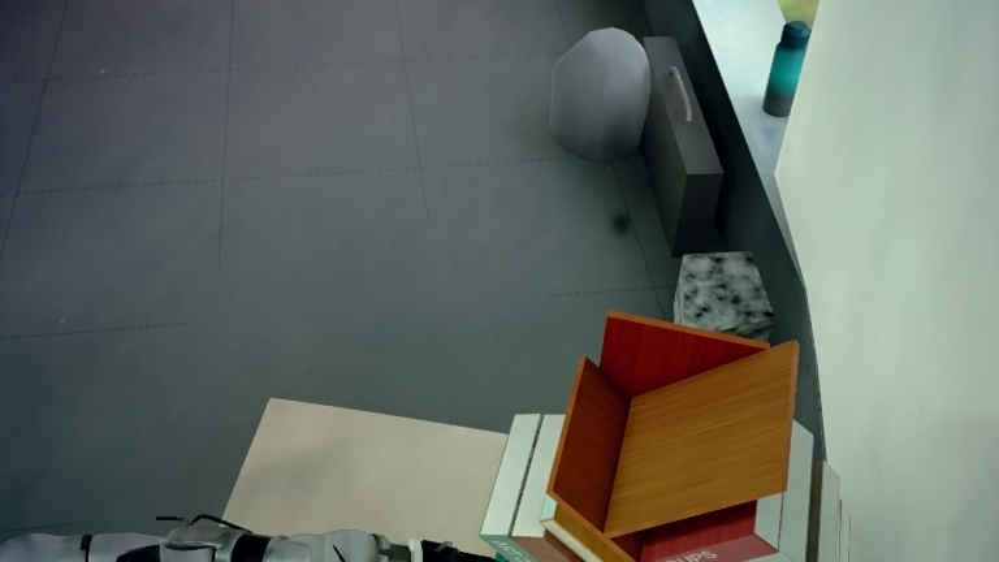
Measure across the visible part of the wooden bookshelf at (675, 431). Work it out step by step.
Real size ≈ 19.5 cm
Endpoints: (660, 524), (692, 328)
Size in pixels = √((692 - 660)² + (524 - 328)²) = 199 px
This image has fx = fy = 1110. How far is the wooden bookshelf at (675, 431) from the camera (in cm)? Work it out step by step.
Distance = focal length · real size / size in pixels = 1110 · 19.5 / 199 = 108.8 cm
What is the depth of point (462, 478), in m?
1.692
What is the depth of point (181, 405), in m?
2.736
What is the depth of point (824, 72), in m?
2.471
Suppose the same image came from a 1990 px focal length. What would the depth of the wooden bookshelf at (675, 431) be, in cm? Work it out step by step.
Distance = focal length · real size / size in pixels = 1990 · 19.5 / 199 = 195.0 cm
